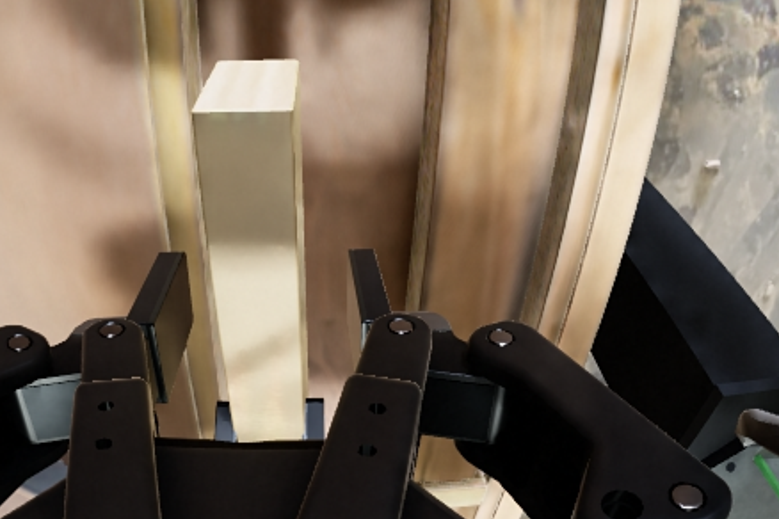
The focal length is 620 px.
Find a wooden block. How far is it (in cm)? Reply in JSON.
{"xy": [248, 251], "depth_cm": 14.2}
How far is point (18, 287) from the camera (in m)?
0.275
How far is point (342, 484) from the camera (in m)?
0.071
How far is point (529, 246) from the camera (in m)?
0.271
